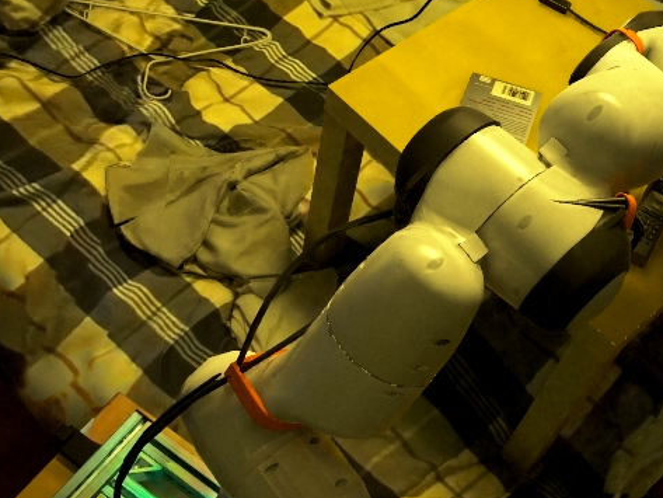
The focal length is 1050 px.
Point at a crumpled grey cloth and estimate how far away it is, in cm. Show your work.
Location: (187, 190)
Endpoints: (106, 191), (285, 222)
Size in the image = √((285 - 106)² + (222 - 191)²) = 182 px
Real size ≈ 32.1 cm
Depth = focal length × real size / size in the image = 1050 × 32.1 / 182 = 185.2 cm
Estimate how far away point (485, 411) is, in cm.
170.1
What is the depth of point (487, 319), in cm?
175.7
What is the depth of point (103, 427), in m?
1.42
